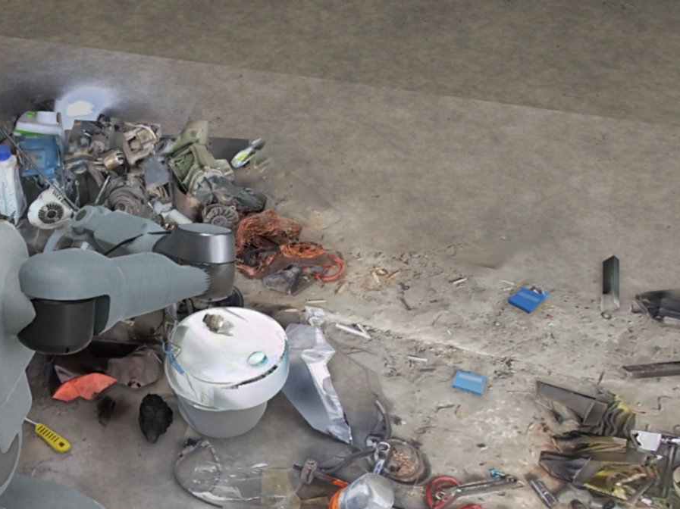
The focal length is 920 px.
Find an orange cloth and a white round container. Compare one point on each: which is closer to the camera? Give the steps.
Orange cloth: pixel (87, 385), depth ≈ 207.5 cm
White round container: pixel (235, 354), depth ≈ 184.0 cm
Depths: 184.0 < 207.5
Closer to the camera: white round container
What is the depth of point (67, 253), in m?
1.197
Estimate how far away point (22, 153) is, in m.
2.323
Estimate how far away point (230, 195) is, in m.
2.390
